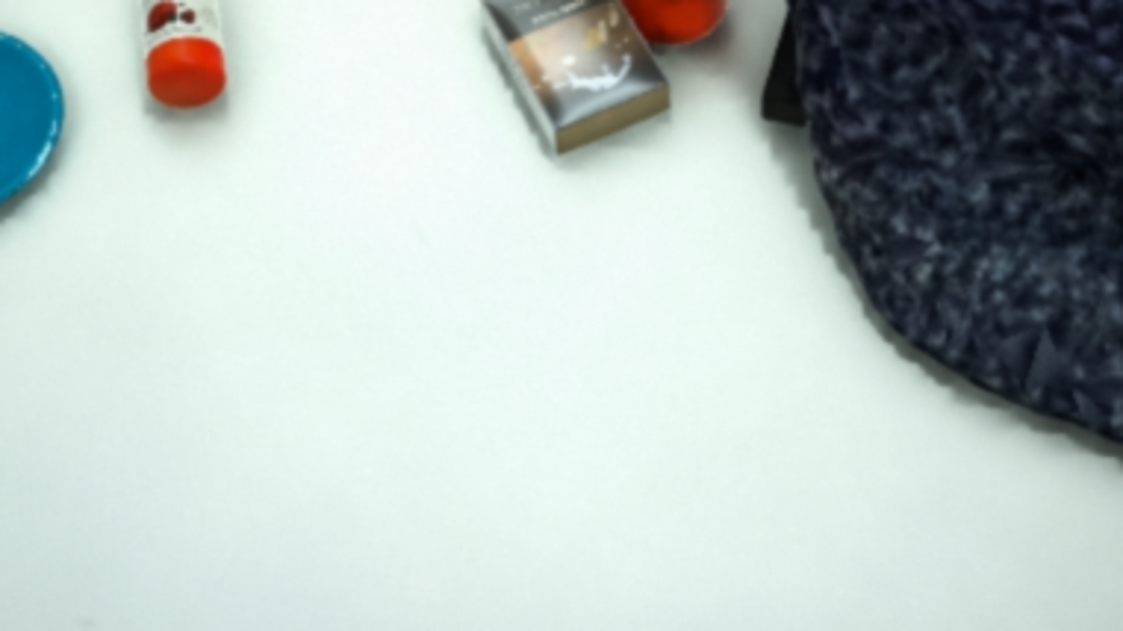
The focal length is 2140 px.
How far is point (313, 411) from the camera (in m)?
0.80
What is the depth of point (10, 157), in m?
0.88
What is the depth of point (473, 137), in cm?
86.4
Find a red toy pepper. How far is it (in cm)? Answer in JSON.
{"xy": [679, 7], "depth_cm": 85.0}
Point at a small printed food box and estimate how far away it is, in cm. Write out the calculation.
Position in the image: (558, 33)
Endpoints: (519, 84), (632, 20)
Size in the image = √((632 - 519)² + (84 - 20)²) = 130 px
Actual size ≈ 5.2 cm
Distance = focal length · actual size / size in the image = 2140 · 5.2 / 130 = 85.6 cm
